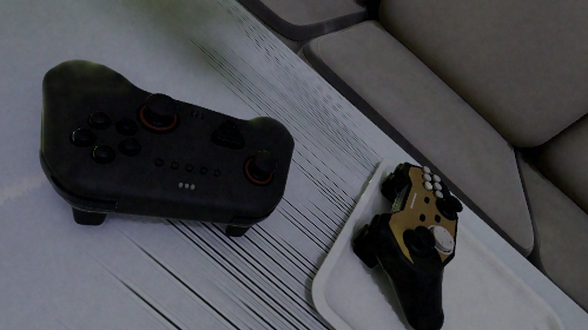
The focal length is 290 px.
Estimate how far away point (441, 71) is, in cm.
95.8
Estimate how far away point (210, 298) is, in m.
0.17
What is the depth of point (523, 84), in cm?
88.1
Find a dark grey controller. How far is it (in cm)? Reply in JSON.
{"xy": [131, 131], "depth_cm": 15.0}
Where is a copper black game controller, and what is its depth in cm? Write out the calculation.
Location: (404, 250)
Edges: (354, 238), (454, 254)
Apparent size = √((454 − 354)² + (254 − 238)²) = 101 px
True size ≈ 8.1 cm
Distance from the camera = focal length × true size / apparent size = 290 × 8.1 / 101 = 23.3 cm
